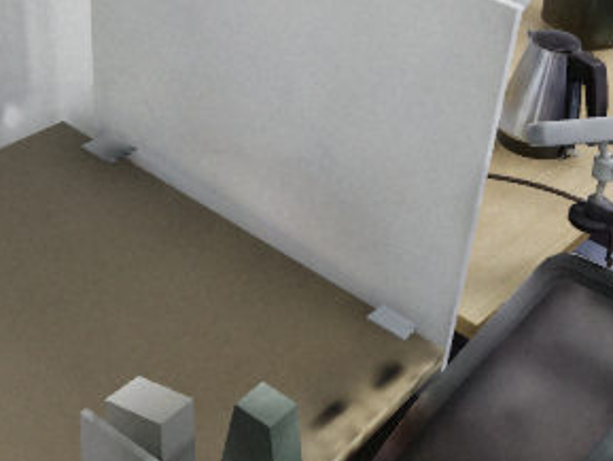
the spot at (x=244, y=205) camera depth: 5ft
camera-nearest of the spot at (x=189, y=39) and the spot at (x=533, y=151): The spot at (x=189, y=39)
the spot at (x=183, y=24) depth estimate: 5ft
